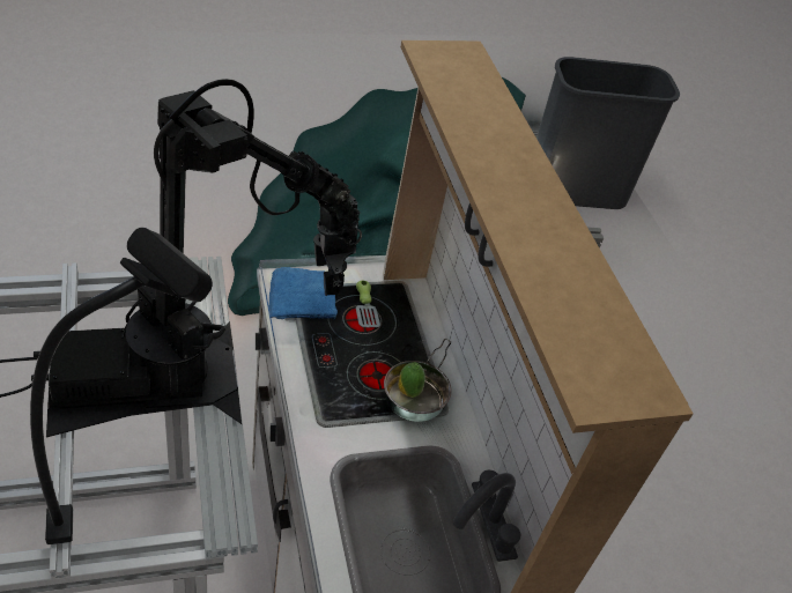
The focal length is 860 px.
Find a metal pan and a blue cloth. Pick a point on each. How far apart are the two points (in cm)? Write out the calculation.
Metal pan: at (438, 397), depth: about 124.7 cm
Blue cloth: at (297, 283), depth: about 136.3 cm
Gap across the image: about 27.3 cm
Depth gap = 136.3 - 124.7 = 11.6 cm
Distance = sqrt(gap across the image^2 + depth gap^2) = sqrt(27.3^2 + 11.6^2) = 29.7 cm
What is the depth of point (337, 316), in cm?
133.5
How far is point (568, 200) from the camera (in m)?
0.917
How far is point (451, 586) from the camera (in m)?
1.106
